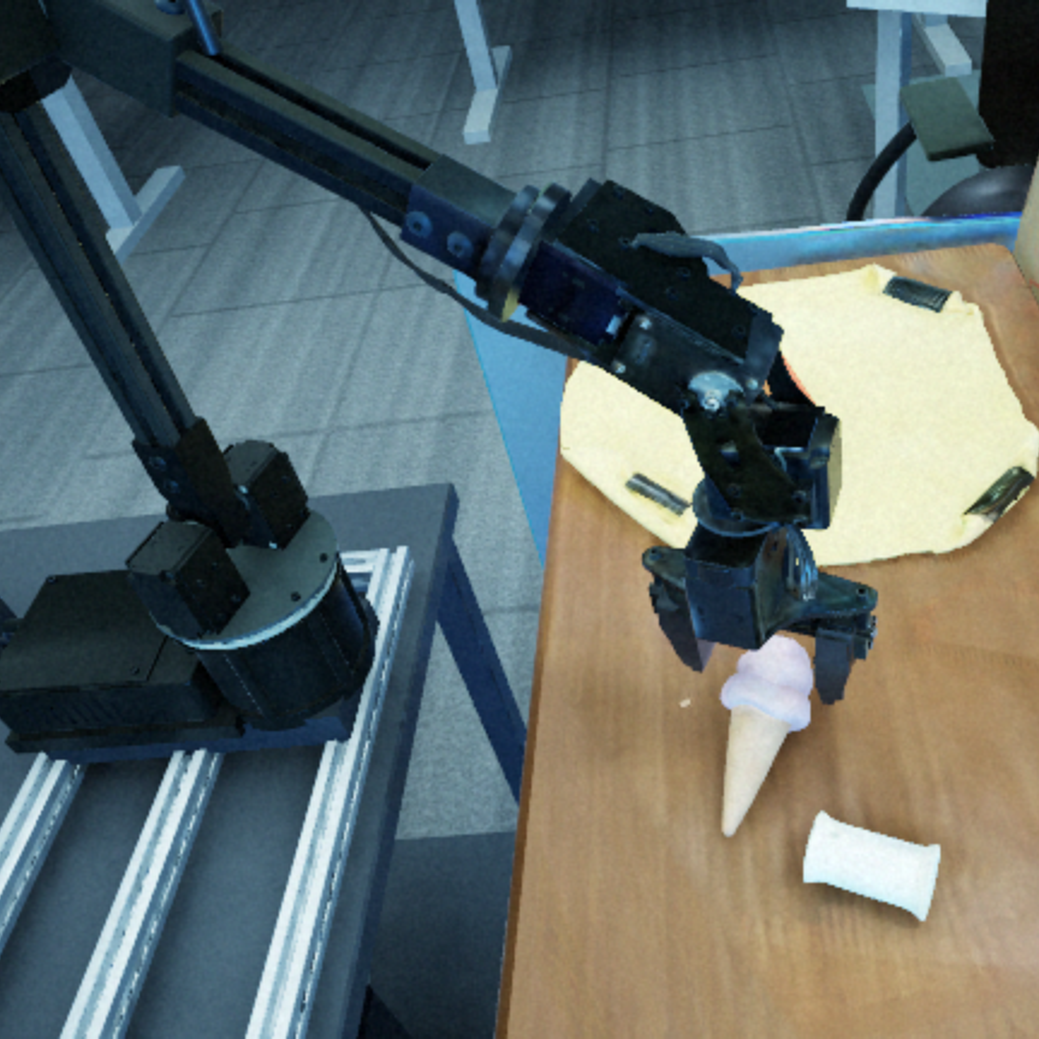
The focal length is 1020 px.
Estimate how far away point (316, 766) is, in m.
0.59
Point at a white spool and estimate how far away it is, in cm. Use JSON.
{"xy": [891, 857], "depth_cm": 40.6}
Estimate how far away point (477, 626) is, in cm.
82.4
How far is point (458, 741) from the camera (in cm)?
136.5
